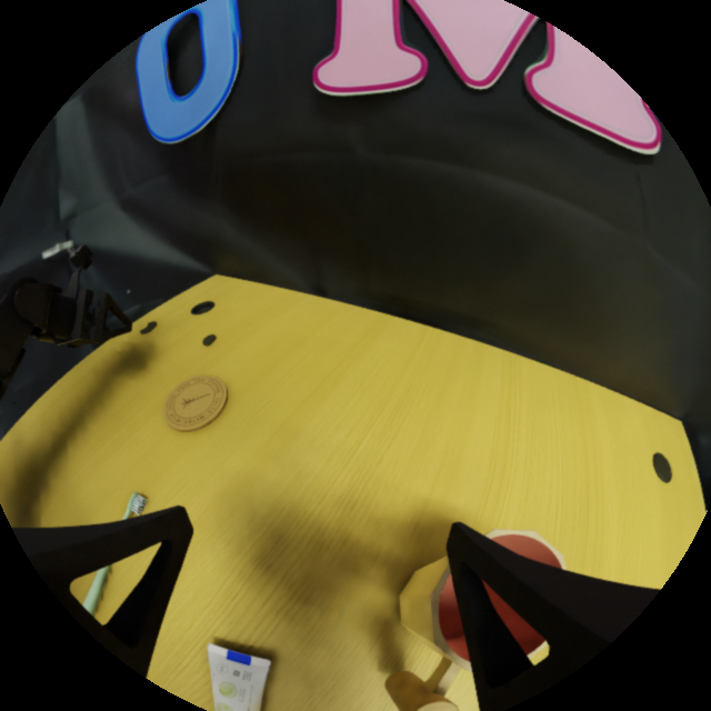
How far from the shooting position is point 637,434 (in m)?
0.232

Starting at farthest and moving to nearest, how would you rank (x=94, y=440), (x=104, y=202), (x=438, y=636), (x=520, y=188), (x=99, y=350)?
(x=104, y=202) > (x=99, y=350) > (x=94, y=440) > (x=520, y=188) > (x=438, y=636)

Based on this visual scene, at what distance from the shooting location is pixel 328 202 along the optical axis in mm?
320

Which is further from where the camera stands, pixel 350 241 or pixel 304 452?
pixel 350 241

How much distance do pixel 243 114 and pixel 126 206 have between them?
0.570m

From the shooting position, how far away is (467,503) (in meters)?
0.209

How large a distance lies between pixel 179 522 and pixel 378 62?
0.365 meters

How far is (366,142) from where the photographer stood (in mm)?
224

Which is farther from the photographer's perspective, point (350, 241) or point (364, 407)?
point (350, 241)

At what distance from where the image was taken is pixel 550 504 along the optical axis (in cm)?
19.2

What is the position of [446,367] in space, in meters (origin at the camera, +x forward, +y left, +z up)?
(0.361, -0.128, -0.017)

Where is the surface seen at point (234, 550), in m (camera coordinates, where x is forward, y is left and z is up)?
(0.170, 0.105, -0.169)

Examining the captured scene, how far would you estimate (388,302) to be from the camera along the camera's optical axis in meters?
0.453

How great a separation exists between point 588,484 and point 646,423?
0.230 m

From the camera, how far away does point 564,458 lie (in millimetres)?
232

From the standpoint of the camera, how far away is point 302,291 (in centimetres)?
54.6

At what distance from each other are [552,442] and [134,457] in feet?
1.672
